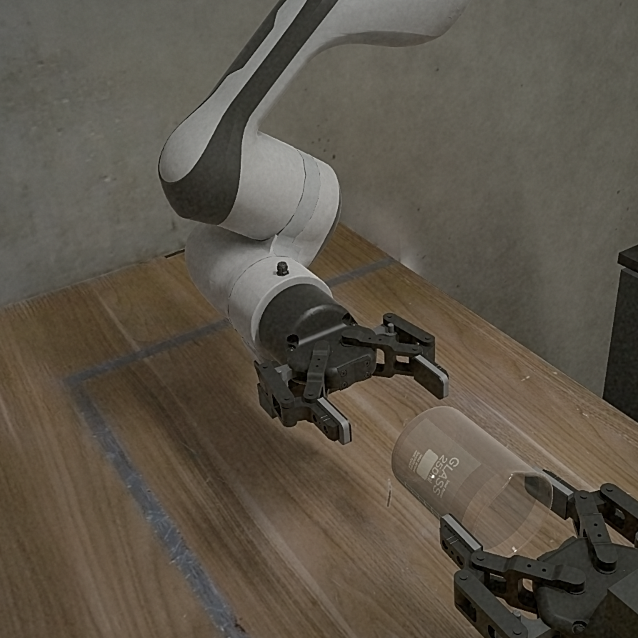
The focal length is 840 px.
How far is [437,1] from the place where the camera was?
719 mm

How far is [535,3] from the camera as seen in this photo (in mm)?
1427

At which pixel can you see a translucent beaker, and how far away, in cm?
[500,502], 61.0 cm

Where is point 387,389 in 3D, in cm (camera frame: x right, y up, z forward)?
(7.8, -8.1, 96.6)

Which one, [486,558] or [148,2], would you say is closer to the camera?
[486,558]

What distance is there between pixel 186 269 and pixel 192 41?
320 millimetres

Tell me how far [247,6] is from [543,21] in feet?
1.85

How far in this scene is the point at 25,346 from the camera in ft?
3.58

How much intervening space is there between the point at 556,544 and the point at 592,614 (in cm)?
30.2

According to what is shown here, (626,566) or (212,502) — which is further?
(212,502)

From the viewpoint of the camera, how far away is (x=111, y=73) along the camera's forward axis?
1.12 metres

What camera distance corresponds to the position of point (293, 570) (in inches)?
29.83

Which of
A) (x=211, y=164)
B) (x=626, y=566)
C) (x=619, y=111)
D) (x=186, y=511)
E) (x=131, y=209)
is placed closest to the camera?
(x=626, y=566)

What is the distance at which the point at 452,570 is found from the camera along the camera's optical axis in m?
0.75

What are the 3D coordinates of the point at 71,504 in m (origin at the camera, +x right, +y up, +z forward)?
(-0.247, -0.185, 0.846)

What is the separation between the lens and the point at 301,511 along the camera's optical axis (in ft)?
2.68

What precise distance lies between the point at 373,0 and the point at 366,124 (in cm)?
65.8

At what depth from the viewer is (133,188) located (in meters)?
1.21
